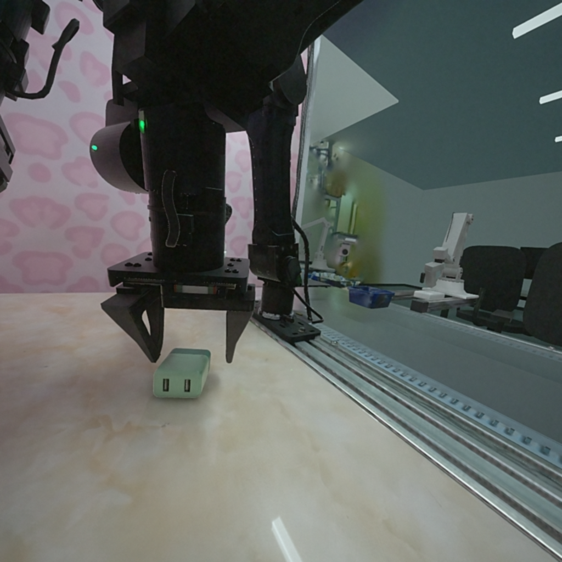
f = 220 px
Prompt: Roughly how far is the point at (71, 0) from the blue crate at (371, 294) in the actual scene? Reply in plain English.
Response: Estimated: 35.4 in.

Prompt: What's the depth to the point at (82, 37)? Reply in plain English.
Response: Looks like 17.8 in.

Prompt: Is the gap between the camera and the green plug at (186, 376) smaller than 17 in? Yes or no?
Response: Yes

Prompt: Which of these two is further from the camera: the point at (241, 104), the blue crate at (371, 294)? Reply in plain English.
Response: The blue crate at (371, 294) is the farther one.

